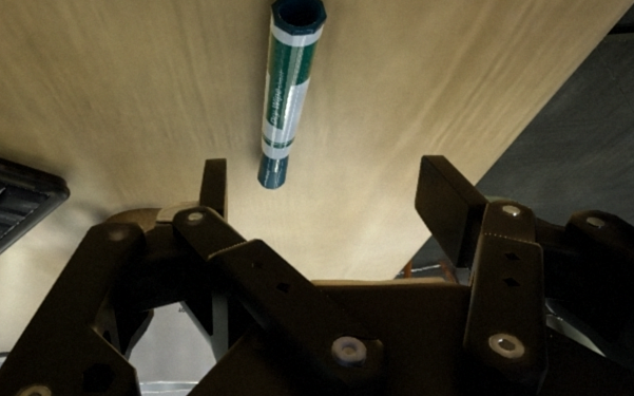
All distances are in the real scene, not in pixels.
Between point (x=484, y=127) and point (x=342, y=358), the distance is 0.232 m.
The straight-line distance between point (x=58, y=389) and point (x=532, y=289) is 0.084 m.
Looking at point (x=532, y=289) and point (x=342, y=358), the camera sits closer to point (x=342, y=358).
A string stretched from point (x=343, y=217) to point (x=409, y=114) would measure 0.140 m.
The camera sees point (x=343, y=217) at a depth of 0.381 m.
